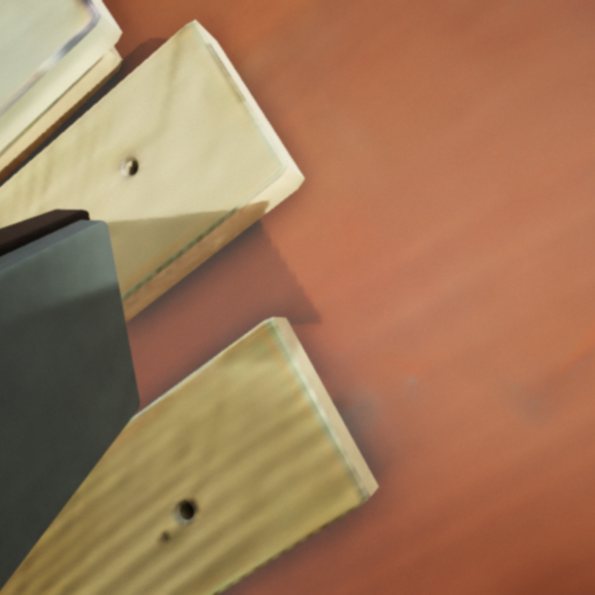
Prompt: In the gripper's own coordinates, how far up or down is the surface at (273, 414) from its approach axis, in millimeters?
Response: Should be 39 mm down.

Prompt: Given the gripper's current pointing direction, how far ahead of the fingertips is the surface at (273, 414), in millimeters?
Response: About 33 mm along the axis.

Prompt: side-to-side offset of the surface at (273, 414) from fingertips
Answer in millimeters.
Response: Roughly 27 mm to the left for the surface at (273, 414).

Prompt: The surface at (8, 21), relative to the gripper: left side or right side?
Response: Pretty sure it's left.

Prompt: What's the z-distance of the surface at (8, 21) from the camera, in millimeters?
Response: 142 mm or so.

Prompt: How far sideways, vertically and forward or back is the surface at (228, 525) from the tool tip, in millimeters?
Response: It needs 37 mm to the left, 63 mm down and 24 mm forward.

